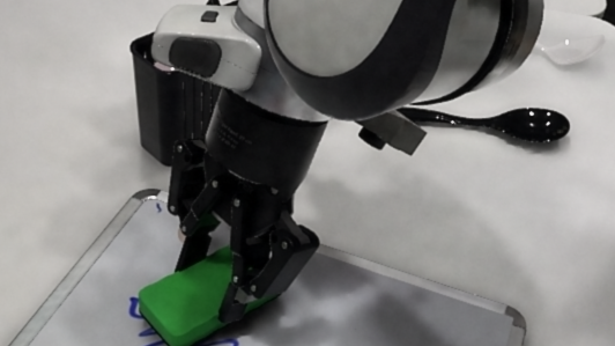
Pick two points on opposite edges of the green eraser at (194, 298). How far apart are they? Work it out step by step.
Real size ≈ 5.6 cm
Endpoints: (181, 272), (212, 334)
Apparent size = √((212 - 181)² + (334 - 272)²) = 69 px
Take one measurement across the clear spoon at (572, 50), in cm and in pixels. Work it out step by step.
Real size ≈ 6.5 cm
Endpoints: (545, 53), (602, 47)
Apparent size = √((602 - 545)² + (53 - 47)²) = 57 px
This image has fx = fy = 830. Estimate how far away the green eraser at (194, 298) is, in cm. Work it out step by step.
Distance = focal length · real size / apparent size = 830 · 5.6 / 69 = 67.4 cm
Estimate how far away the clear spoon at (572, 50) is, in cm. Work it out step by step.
Distance = focal length · real size / apparent size = 830 · 6.5 / 57 = 94.6 cm
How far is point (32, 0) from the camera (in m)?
0.975
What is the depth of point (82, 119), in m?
0.828
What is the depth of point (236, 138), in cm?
53.8
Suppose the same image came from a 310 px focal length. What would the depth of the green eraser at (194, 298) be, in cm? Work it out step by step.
Distance = focal length · real size / apparent size = 310 · 5.6 / 69 = 25.2 cm
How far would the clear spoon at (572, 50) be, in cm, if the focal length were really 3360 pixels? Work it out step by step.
Distance = focal length · real size / apparent size = 3360 · 6.5 / 57 = 383.2 cm
